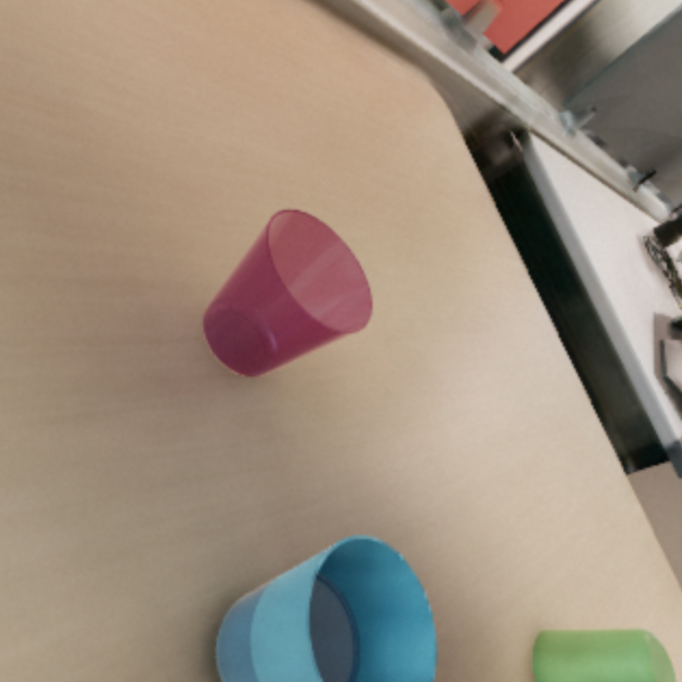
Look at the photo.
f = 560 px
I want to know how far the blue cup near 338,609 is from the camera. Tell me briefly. I'd estimate 26.3 cm.
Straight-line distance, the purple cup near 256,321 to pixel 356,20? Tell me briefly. Roughly 64.6 cm.
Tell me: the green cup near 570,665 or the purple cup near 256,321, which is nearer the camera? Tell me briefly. The purple cup is nearer the lens.
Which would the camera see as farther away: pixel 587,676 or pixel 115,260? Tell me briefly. Pixel 587,676, it's more distant.
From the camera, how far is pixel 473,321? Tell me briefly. Somewhere near 63.5 cm.
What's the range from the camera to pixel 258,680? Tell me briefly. Its depth is about 21.6 cm.
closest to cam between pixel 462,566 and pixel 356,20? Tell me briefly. I'd say pixel 462,566.
